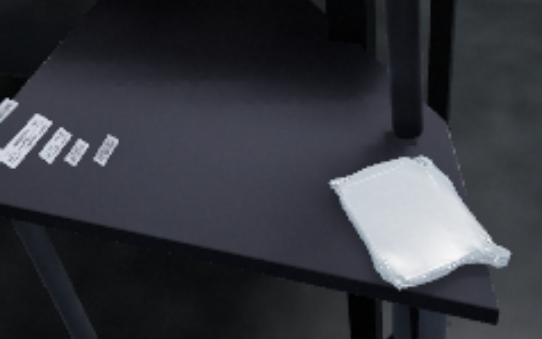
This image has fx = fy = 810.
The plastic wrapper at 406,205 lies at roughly 62.0 cm from the camera.
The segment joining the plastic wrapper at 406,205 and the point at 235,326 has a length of 76.3 cm.
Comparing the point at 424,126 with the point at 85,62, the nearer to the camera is the point at 424,126.
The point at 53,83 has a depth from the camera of 80.5 cm.
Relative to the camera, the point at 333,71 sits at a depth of 77.0 cm.
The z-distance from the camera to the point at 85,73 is 81.0 cm.
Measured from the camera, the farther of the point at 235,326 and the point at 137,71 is the point at 235,326.
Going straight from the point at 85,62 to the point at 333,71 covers 25.3 cm.
